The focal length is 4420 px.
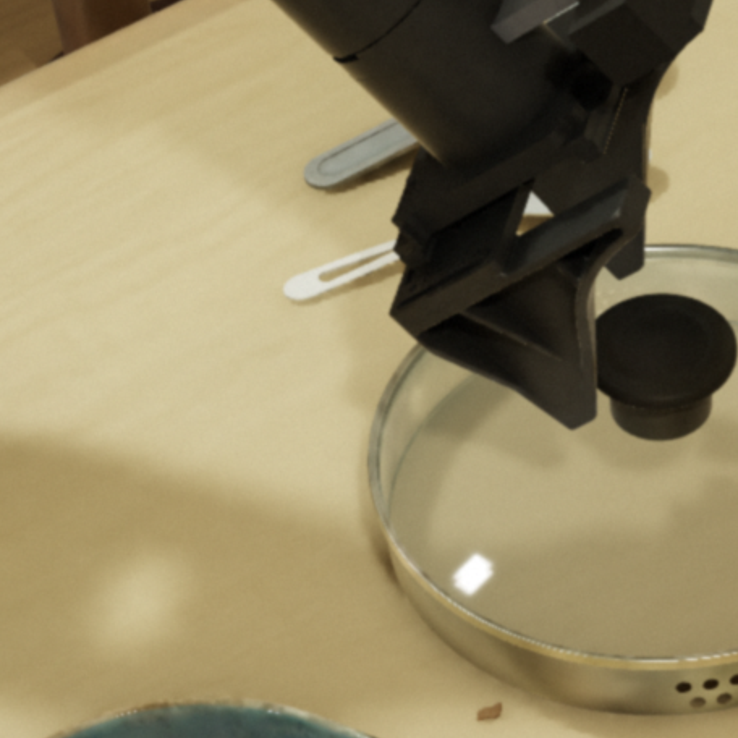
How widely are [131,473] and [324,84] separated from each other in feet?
0.729

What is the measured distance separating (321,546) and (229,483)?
0.048 meters

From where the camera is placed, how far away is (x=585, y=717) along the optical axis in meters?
1.506

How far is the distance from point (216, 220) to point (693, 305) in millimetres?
245

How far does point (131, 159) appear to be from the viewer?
173.0 centimetres

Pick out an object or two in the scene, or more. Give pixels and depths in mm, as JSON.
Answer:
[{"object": "white spoon", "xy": [300, 285], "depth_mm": 1666}]

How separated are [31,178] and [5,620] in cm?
23.4

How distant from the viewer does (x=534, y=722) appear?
1.506 meters

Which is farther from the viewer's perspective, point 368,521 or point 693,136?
point 693,136

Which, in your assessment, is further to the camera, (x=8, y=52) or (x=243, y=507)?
(x=8, y=52)

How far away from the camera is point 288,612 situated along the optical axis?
1550 millimetres

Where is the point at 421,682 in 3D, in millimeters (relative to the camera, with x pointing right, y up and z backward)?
(18, -108, -1523)

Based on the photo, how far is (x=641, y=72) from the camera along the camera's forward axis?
1380 millimetres

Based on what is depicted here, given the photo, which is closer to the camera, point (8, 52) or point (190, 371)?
point (190, 371)

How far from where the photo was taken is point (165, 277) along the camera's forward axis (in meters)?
1.679

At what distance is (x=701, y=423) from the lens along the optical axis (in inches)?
60.14

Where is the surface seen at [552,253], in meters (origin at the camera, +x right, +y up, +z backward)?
(0.059, 0.037, -1.420)

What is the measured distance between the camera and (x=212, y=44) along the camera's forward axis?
1776 millimetres
